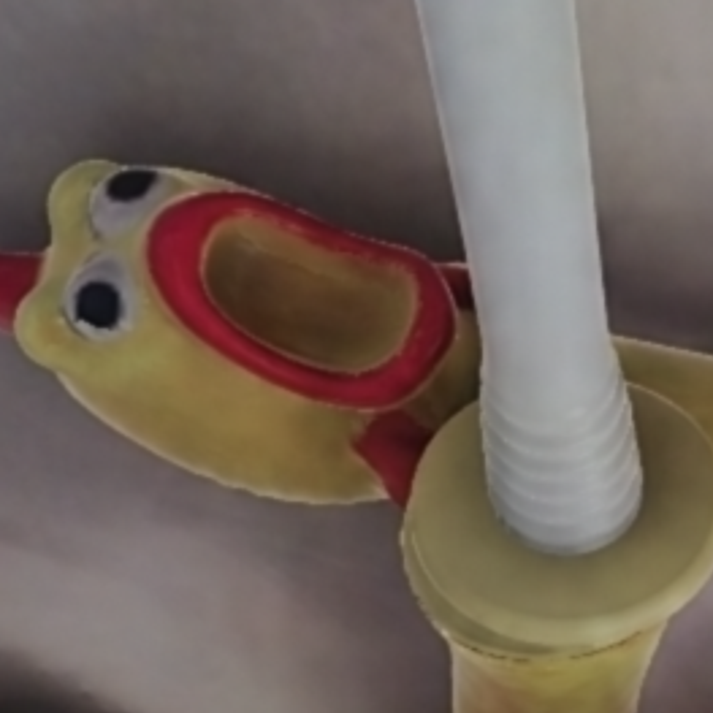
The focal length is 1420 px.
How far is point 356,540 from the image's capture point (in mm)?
234

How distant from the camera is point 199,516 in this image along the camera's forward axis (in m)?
0.23

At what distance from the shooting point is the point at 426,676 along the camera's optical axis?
248 mm

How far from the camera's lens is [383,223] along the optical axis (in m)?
0.20

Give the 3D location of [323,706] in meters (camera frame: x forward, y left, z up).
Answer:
(0.254, 0.006, -0.063)

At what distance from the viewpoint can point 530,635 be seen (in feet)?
0.46

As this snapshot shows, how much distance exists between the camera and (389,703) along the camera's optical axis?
0.25m

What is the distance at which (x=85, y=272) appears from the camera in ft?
0.56

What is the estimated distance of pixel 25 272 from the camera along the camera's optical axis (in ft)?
0.61

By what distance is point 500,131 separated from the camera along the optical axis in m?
0.10

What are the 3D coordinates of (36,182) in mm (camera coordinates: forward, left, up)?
(205, 44, 24)

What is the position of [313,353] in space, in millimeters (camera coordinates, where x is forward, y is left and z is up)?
(170, 5, 0)

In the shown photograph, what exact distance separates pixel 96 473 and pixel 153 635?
0.115ft
